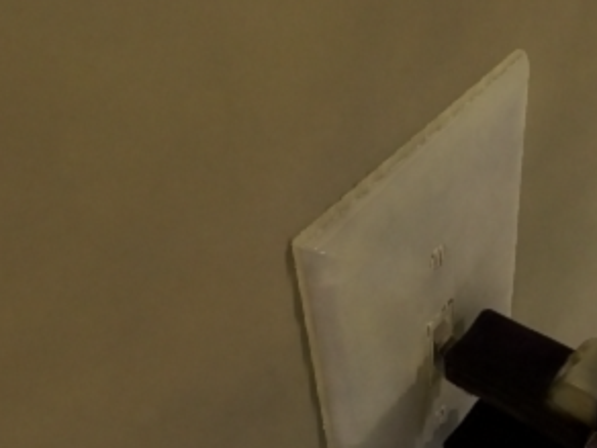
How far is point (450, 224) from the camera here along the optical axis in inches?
6.99

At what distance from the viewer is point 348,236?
0.473ft

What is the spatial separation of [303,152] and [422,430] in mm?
108

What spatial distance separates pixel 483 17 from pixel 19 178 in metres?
0.107

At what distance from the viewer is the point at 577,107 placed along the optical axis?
22.6 cm

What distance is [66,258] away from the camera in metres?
0.104

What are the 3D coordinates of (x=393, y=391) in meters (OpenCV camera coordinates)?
(0.023, 0.039, 0.183)

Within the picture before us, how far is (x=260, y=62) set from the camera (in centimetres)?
11.8

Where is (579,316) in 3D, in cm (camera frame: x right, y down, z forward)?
(11.5, 3.8, 31.5)

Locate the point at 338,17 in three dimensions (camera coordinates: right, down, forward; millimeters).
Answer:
(7, -33, 128)

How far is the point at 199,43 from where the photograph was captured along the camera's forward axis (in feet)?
0.354

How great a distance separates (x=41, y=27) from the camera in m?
0.090

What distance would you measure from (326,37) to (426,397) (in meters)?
0.111

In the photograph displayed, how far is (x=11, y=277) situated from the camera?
0.099m

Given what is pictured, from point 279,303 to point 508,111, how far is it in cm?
7.2

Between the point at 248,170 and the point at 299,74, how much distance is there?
17 millimetres

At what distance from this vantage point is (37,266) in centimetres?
10.1
